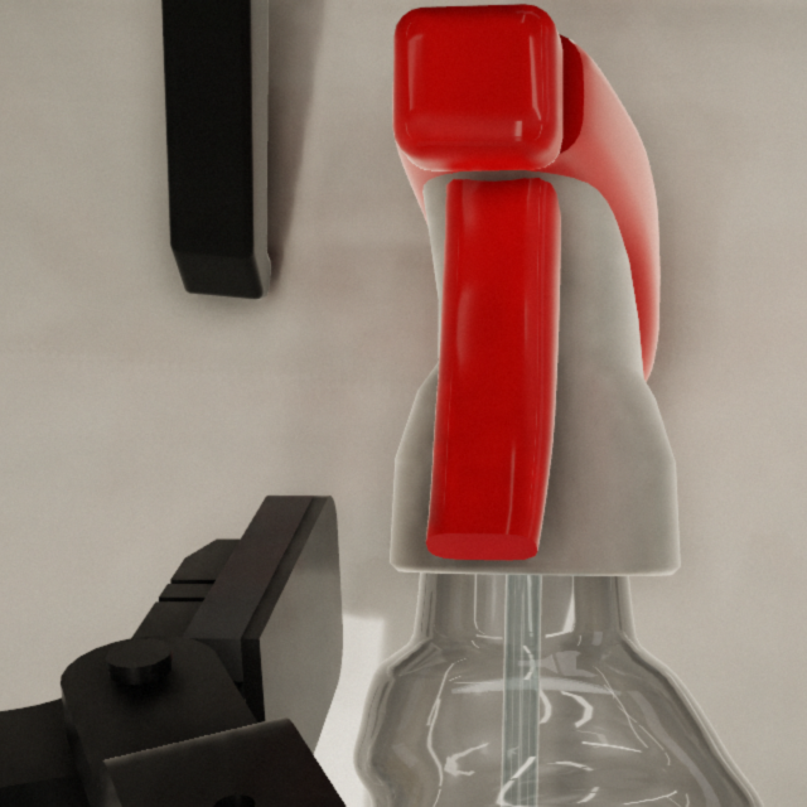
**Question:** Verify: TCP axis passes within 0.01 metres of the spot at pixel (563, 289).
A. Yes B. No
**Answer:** B

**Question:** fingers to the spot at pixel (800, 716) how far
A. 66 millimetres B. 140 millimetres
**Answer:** A

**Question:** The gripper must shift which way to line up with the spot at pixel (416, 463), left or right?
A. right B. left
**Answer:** B

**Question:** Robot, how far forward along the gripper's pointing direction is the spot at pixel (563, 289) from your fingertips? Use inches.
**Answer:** 0.5 inches

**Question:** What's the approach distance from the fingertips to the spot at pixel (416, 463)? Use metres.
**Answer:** 0.010 metres

